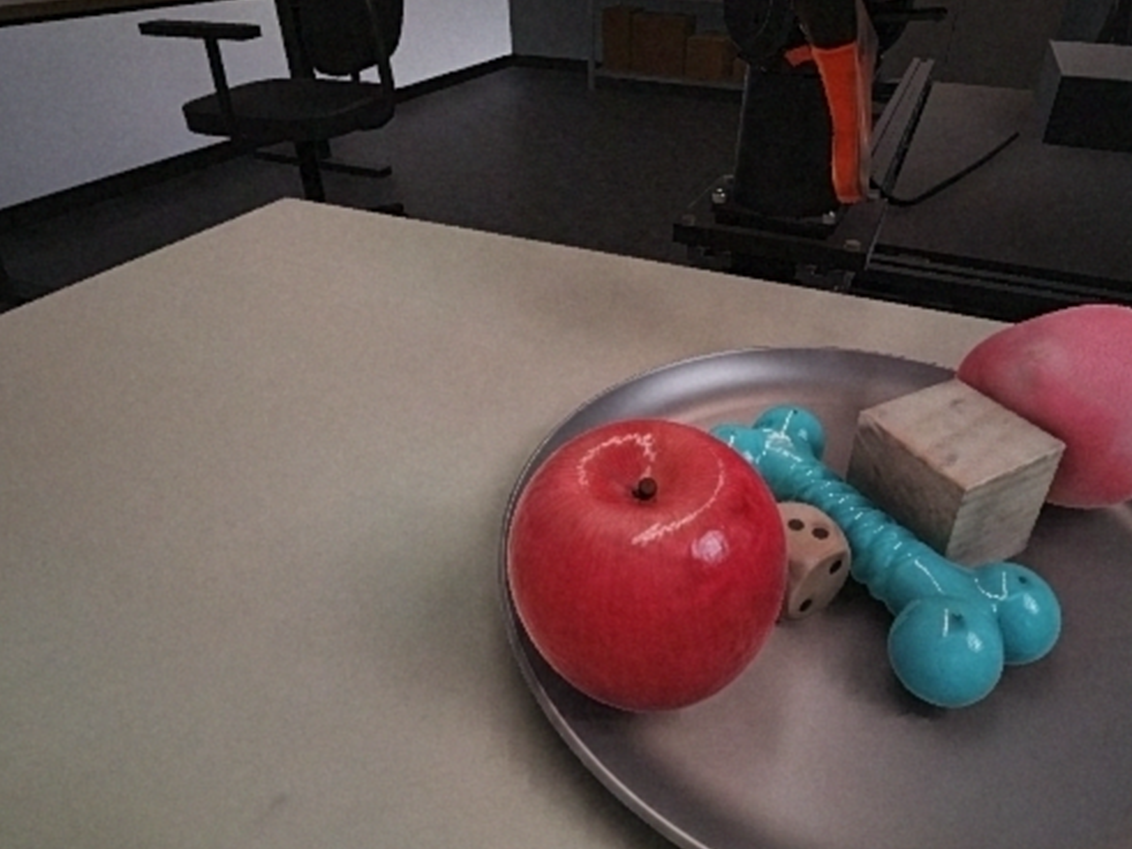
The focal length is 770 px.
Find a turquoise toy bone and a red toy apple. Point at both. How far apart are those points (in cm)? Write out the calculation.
Turquoise toy bone: pixel (976, 633), depth ≈ 21.4 cm
Red toy apple: pixel (639, 508), depth ≈ 19.7 cm
Gap across the image ≈ 10.1 cm
Depth gap = 21.4 - 19.7 = 1.7 cm
Straight-line distance = √(gap across the image² + depth gap²) = √(10.1² + 1.7²) = 10.2 cm
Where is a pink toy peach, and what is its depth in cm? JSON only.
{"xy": [1126, 418], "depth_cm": 25.6}
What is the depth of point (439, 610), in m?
0.258
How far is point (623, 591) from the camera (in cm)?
18.2
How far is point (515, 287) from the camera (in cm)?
47.2
